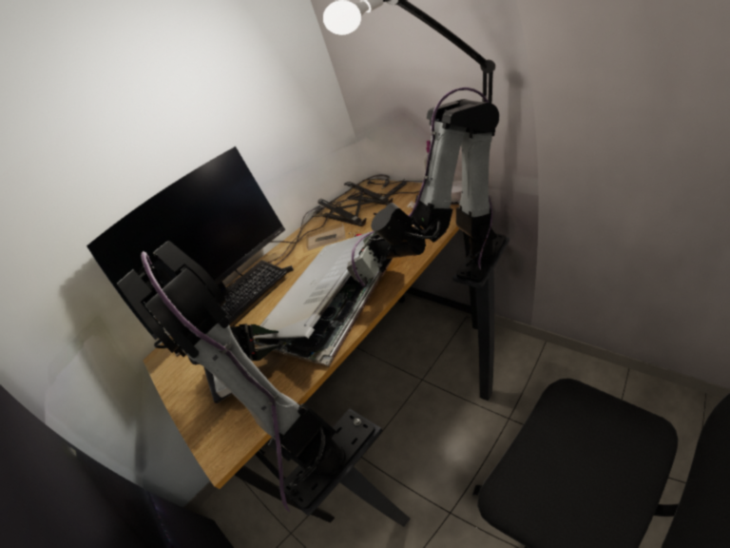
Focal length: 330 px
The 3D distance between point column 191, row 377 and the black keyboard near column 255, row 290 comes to 12.9 inches.
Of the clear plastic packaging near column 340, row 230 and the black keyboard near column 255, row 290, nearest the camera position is the black keyboard.
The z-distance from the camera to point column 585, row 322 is 45.9 inches.
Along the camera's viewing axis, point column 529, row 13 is 24.7 inches out.
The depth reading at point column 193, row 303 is 12.7 inches.
